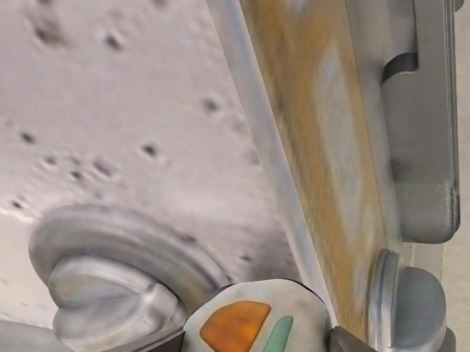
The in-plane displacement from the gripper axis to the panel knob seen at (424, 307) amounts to 2.4 in to the right and 3.4 in down.
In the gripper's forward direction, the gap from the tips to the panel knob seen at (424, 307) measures 3.5 in.
